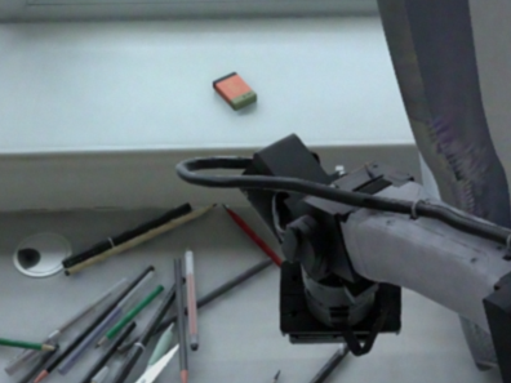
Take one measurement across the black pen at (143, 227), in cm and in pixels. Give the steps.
Physical size ≈ 9.0 cm
Opposite edges: (112, 242), (190, 205)
Size in the image = √((190 − 112)² + (242 − 205)²) = 86 px
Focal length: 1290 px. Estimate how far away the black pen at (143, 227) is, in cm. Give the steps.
Depth = focal length × physical size / size in the image = 1290 × 9.0 / 86 = 135.0 cm
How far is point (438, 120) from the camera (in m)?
0.976
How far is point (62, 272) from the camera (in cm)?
129.0
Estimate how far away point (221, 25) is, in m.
1.378
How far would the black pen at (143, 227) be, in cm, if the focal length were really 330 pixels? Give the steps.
Depth = focal length × physical size / size in the image = 330 × 9.0 / 86 = 34.5 cm
